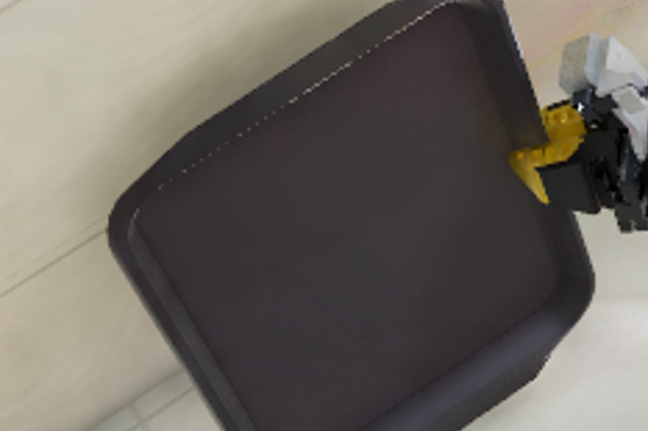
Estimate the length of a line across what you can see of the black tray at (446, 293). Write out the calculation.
True size ≈ 30.5 cm
Opposite edges: (183, 373), (550, 136)
Apparent size = √((550 − 183)² + (373 − 136)²) = 437 px
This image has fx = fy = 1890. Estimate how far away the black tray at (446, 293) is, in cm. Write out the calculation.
Distance = focal length × true size ÷ apparent size = 1890 × 30.5 ÷ 437 = 131.9 cm
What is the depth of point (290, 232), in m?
1.291
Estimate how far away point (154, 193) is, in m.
1.216
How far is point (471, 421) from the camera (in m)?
1.457
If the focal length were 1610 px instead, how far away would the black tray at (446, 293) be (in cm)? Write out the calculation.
Distance = focal length × true size ÷ apparent size = 1610 × 30.5 ÷ 437 = 112.4 cm
